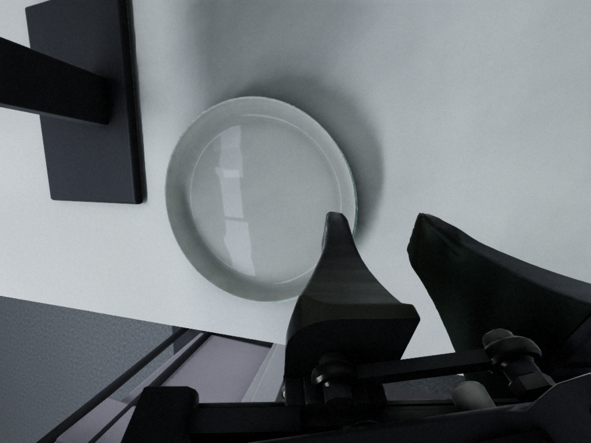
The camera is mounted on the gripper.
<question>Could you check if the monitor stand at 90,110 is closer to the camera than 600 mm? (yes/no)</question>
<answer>Yes.</answer>
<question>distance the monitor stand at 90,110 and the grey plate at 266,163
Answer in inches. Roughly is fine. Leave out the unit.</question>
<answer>8</answer>
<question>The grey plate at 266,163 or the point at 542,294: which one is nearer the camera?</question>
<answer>point at 542,294</answer>
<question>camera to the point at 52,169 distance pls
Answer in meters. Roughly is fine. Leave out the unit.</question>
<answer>0.33</answer>
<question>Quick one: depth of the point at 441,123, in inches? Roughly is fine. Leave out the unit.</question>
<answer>8</answer>
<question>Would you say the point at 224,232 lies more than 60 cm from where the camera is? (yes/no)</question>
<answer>No.</answer>
